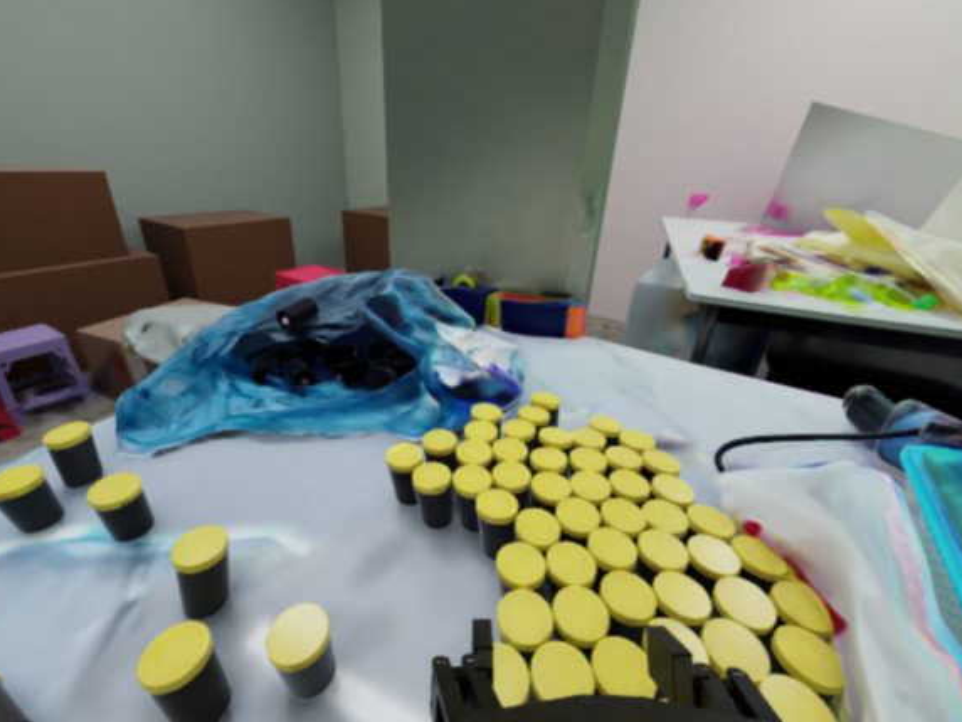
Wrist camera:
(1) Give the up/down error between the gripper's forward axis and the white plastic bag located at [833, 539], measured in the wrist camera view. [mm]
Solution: up 15
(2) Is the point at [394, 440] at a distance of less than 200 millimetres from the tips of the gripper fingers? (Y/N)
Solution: N
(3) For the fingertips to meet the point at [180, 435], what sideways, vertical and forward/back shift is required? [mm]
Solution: left 343, up 74, forward 262
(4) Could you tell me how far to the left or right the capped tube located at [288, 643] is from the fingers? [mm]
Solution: left 135
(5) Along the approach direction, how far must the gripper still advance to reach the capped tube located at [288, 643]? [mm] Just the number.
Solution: 62
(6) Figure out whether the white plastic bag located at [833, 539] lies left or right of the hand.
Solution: right
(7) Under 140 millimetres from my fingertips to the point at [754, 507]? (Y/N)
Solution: N
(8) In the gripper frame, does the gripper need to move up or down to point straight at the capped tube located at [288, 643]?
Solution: down
